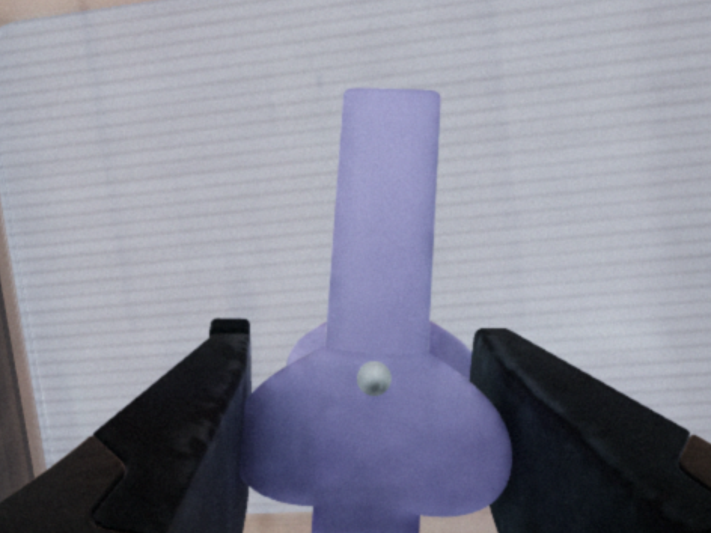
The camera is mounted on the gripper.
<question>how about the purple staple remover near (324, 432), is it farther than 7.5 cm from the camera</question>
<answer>Yep.</answer>
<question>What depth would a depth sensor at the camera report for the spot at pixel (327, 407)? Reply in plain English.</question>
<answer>9.5 cm from the camera.</answer>
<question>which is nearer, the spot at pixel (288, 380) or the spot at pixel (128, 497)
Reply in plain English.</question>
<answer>Going with the spot at pixel (128, 497).</answer>
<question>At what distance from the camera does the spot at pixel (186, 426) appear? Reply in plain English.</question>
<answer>7.7 cm from the camera.</answer>
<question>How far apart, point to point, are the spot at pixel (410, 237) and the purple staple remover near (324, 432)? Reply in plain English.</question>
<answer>Roughly 2.4 cm.</answer>
